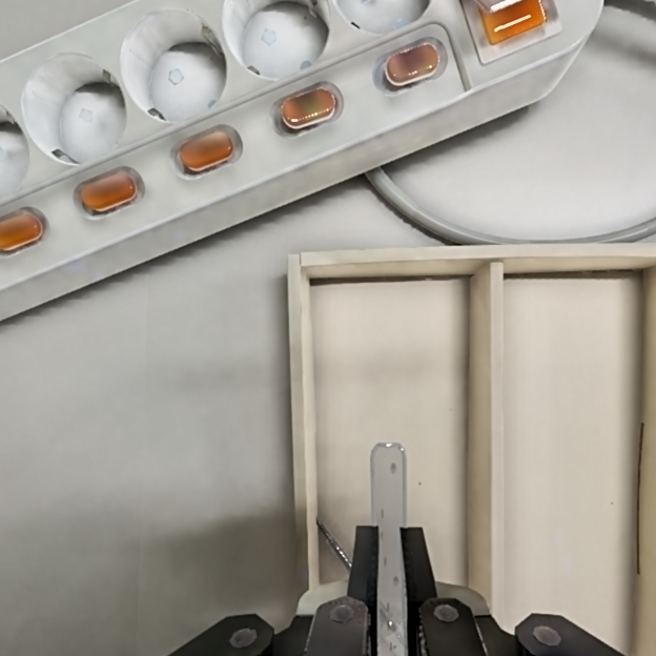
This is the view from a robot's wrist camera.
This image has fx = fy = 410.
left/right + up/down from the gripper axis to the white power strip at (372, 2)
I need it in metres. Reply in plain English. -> Aligning the claw with the white power strip at (372, 2) in the gripper's frame takes 0.006m to the left and 0.202m up.
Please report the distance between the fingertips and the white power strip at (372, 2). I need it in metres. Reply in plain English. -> The distance separating the white power strip at (372, 2) from the fingertips is 0.210m.
